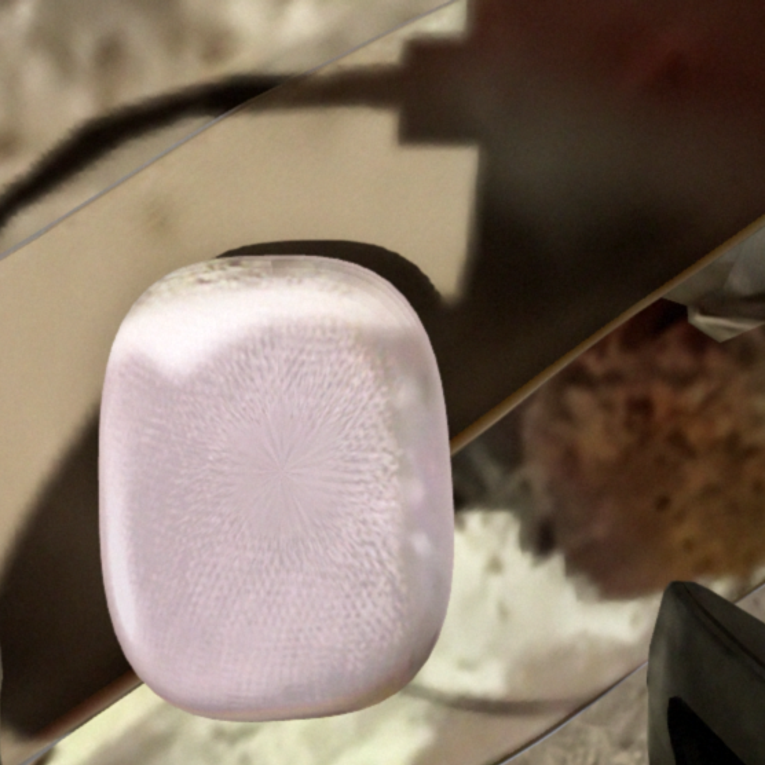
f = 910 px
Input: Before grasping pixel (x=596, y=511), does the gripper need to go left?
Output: No.
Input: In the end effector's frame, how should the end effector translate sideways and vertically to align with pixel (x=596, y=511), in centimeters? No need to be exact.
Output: It's 9 cm right and 11 cm down.
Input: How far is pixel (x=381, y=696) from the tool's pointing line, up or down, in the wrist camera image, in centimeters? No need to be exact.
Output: Should be 2 cm down.
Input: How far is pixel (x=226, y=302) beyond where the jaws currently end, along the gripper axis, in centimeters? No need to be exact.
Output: 4 cm along the approach axis.
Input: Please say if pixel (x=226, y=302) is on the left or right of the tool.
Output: Pretty sure it's left.
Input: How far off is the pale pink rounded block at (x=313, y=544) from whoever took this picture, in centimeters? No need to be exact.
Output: Estimated at 12 cm.
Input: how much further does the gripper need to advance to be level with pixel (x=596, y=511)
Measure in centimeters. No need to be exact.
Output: 17 cm in the pointing direction.
